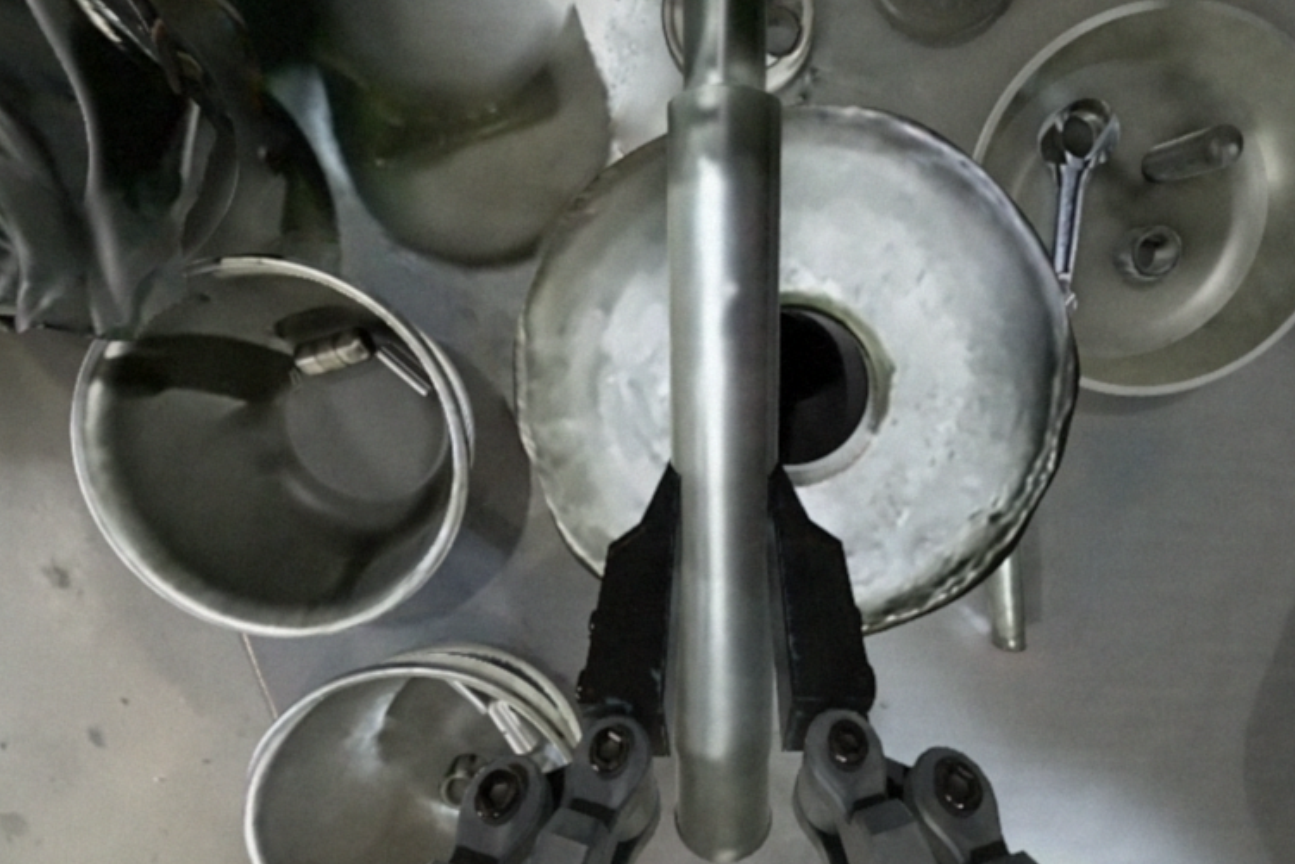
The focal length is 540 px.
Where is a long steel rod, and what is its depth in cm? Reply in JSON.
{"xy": [730, 294], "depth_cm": 10.5}
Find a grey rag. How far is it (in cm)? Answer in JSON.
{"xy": [37, 152], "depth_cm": 27.5}
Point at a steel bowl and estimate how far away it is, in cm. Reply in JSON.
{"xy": [262, 497], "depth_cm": 36.9}
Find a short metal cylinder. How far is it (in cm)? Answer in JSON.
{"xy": [337, 345], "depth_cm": 34.7}
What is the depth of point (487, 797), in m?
0.06
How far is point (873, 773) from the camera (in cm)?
6.8
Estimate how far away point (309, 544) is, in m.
0.37
